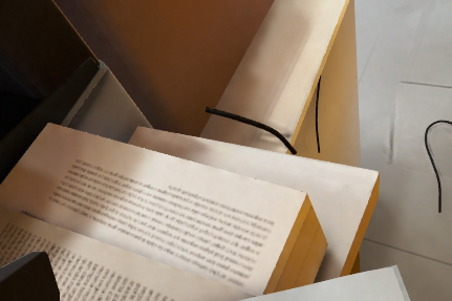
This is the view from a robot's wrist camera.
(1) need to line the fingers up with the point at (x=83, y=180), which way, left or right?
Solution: Left.
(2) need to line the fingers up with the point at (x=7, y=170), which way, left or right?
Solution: Left.
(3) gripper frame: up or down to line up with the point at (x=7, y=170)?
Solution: Down.
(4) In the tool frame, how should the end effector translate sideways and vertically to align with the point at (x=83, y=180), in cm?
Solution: 10.5 cm to the left, 7.7 cm down.
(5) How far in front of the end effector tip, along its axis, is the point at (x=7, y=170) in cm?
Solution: 20.8 cm.
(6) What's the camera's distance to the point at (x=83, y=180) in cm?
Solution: 27.0 cm.
